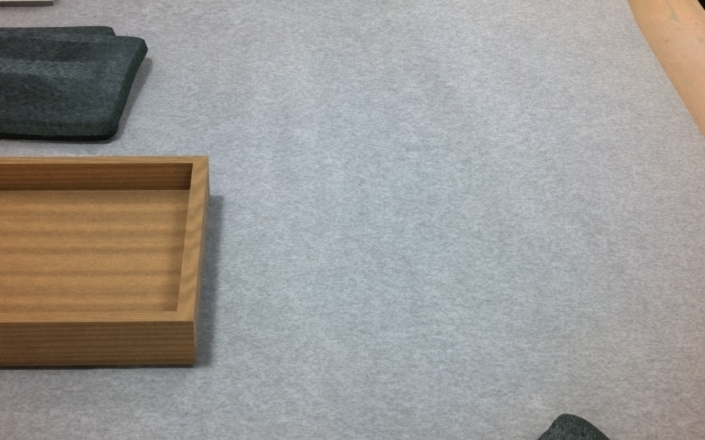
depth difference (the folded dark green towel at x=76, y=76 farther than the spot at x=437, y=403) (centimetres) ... 25
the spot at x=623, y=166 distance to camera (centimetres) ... 93
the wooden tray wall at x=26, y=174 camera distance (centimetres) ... 87
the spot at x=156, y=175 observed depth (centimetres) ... 88
